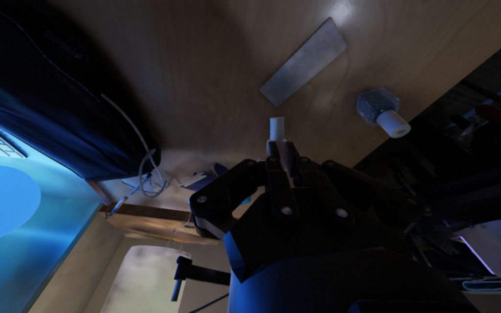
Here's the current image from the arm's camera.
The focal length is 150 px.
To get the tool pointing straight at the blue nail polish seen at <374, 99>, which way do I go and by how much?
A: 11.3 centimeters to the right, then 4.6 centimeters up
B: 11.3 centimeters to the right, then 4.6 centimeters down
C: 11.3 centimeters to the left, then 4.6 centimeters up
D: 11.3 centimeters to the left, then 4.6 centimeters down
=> A
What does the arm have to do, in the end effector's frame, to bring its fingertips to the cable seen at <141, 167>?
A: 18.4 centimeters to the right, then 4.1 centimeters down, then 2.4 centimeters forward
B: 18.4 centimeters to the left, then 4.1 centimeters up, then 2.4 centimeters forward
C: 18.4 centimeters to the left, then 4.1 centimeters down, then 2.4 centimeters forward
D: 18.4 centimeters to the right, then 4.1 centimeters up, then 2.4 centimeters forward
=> C
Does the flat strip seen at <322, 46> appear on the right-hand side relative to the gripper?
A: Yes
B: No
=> A
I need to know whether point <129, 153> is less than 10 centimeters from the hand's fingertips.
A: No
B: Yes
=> A
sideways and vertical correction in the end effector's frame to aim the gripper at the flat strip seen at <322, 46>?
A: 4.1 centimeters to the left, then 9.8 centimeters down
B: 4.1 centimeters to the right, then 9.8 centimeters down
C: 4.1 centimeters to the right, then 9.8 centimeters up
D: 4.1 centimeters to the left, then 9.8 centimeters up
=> C
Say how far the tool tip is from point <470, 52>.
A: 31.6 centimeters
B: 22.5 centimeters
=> B
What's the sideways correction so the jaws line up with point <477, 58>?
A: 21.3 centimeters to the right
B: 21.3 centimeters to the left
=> A
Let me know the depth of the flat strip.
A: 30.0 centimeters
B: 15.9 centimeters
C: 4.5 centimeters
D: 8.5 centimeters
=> B
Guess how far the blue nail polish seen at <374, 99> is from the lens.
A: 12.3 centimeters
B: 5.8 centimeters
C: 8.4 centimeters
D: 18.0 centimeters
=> D
